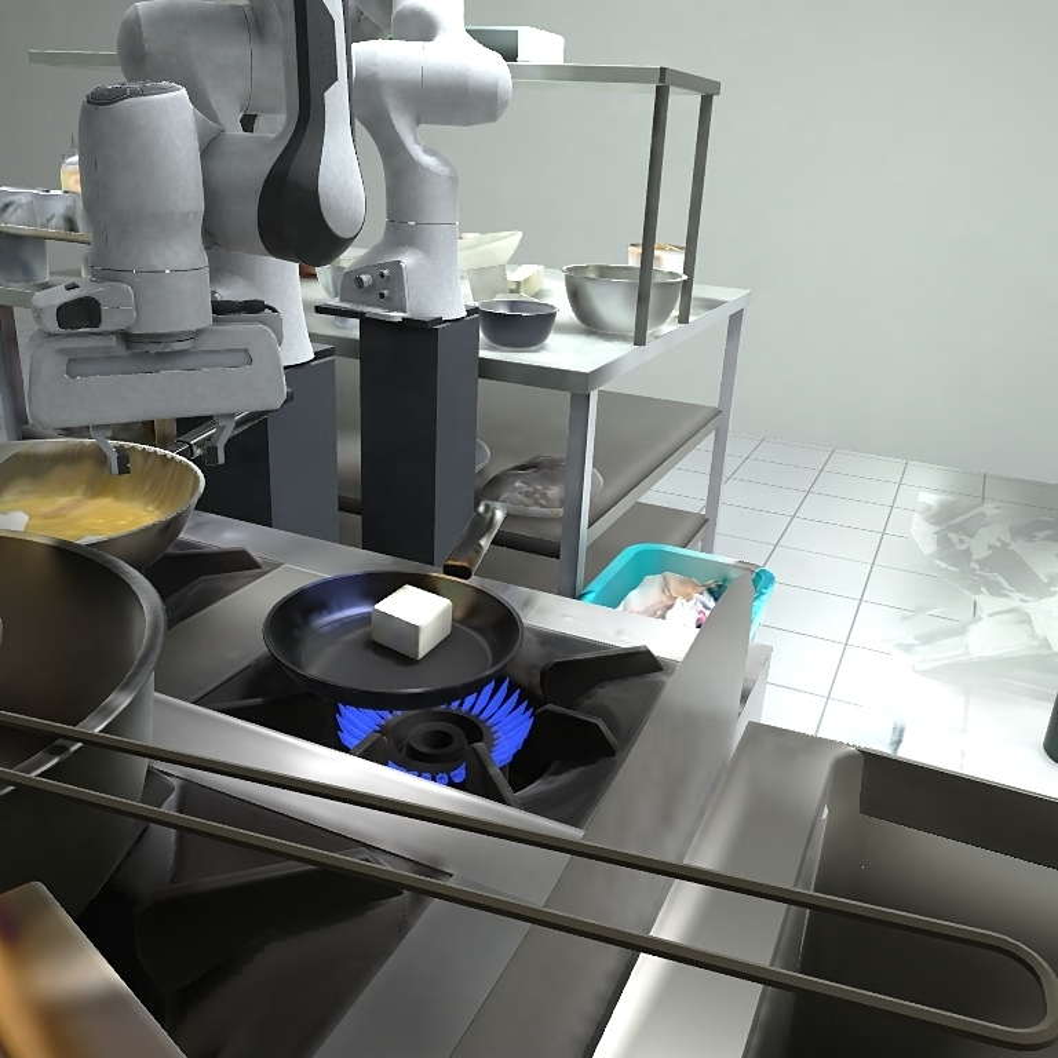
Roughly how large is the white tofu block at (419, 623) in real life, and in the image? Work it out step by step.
True size ≈ 6.0 cm
Edge pixels: (377, 604), (446, 635)
Size in the image = √((446 - 377)² + (635 - 604)²) = 76 px
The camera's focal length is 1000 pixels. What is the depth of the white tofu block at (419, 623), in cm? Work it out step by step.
Distance from the camera = focal length · true size / size in the image = 1000 · 6.0 / 76 = 78.9 cm
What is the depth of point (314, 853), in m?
0.262
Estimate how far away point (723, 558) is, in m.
1.999
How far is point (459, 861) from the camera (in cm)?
44.1
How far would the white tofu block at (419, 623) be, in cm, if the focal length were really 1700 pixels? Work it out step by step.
Distance from the camera = focal length · true size / size in the image = 1700 · 6.0 / 76 = 134.2 cm
